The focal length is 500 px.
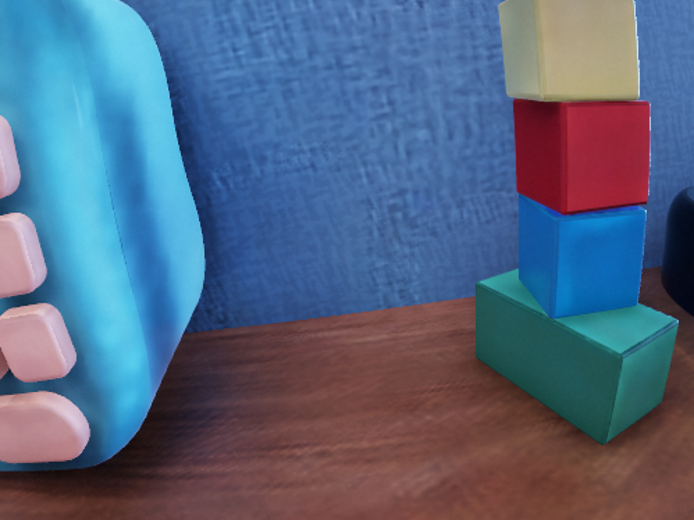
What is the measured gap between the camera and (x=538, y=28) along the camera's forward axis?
0.103 m

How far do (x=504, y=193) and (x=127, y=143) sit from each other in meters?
0.154

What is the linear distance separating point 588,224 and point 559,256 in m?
0.012

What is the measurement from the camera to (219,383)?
172 millimetres

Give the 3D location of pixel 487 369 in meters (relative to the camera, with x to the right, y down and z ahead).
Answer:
(0.048, 0.037, 0.163)

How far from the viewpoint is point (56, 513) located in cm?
11.0

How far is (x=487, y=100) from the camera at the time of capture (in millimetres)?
194

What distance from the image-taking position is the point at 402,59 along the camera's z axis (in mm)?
186

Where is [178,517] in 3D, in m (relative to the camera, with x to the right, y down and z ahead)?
(-0.043, 0.067, 0.111)

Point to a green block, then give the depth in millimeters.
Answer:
(605, 378), 112 millimeters

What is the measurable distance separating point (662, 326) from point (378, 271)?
4.88 inches

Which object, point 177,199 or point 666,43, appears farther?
point 666,43

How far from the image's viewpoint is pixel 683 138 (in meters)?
0.204

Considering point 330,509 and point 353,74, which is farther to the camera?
point 353,74

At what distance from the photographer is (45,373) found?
9.9cm

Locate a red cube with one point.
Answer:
[588,177]

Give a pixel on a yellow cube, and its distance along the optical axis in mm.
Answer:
(602, 61), 105 mm

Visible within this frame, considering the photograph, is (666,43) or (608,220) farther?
(666,43)

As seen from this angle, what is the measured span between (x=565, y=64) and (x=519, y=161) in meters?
0.038

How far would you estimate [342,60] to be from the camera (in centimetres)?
18.5

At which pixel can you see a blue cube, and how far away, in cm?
(600,264), 12.2 cm
